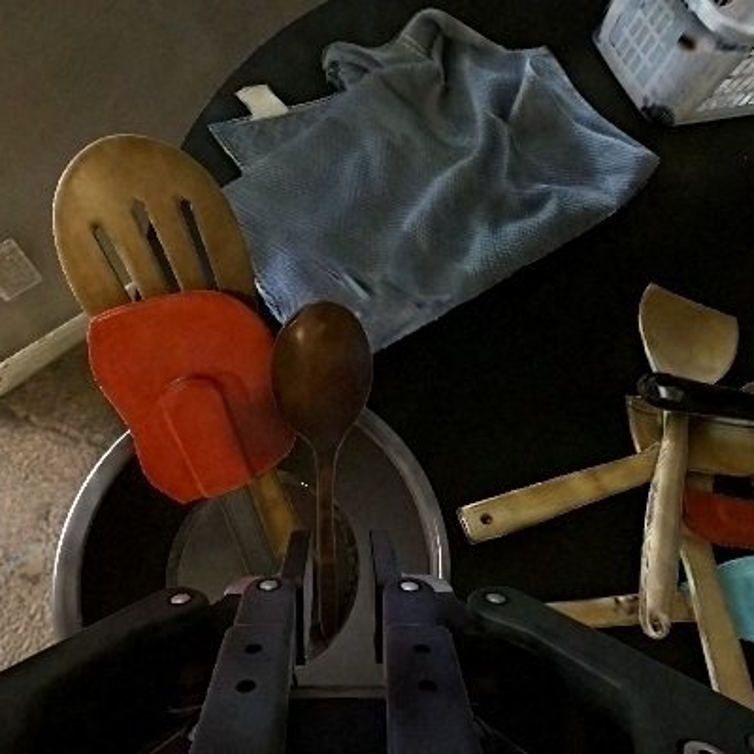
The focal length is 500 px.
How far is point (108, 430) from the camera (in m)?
1.09
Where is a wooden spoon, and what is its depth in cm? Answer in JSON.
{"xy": [336, 389], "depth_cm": 18.9}
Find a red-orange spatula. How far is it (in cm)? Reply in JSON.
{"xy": [174, 400], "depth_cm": 17.9}
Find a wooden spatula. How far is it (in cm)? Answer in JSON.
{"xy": [655, 547], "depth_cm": 33.2}
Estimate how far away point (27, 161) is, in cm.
75.1
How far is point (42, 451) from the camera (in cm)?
105.6
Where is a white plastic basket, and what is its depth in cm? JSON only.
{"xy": [728, 48], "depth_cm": 46.9}
